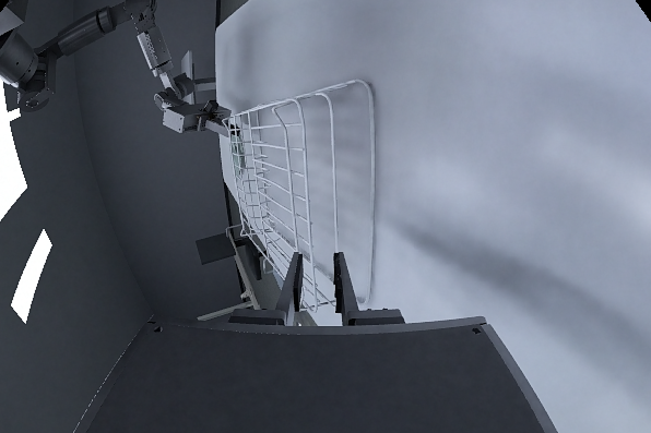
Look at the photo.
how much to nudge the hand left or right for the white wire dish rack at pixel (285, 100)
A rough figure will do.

left 4 cm

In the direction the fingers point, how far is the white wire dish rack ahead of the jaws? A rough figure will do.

around 12 cm

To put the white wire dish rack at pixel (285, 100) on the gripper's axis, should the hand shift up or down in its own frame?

up

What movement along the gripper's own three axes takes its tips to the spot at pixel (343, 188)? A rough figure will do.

right 3 cm, up 2 cm, forward 17 cm

